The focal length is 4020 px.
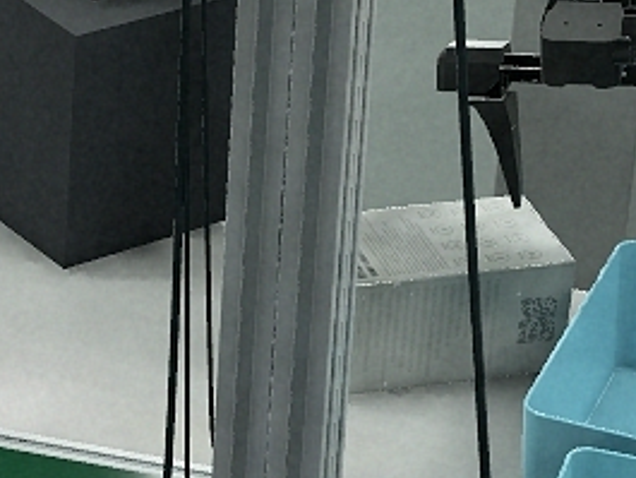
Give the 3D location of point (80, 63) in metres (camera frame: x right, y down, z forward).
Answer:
(-0.156, -0.115, 2.640)

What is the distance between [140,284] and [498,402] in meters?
0.267

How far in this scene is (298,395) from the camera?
5.730 feet

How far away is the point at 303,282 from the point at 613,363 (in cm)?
94.2

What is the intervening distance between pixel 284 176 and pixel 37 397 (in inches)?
35.29

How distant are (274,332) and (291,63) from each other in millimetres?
129

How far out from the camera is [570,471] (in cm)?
237.9

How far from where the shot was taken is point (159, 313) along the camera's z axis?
2674mm

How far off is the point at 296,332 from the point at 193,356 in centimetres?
89.9

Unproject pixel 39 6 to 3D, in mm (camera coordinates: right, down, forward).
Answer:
(-184, -154, 2662)

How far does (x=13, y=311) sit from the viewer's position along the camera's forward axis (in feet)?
8.735

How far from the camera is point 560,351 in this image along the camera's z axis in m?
2.489

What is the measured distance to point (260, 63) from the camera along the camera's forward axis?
66.00 inches

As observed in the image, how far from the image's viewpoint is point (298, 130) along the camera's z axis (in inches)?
66.31

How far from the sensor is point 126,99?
267.9 centimetres

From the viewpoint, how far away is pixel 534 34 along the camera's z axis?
2.835 metres

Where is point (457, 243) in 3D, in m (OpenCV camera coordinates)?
(0.090, 0.003, 2.615)
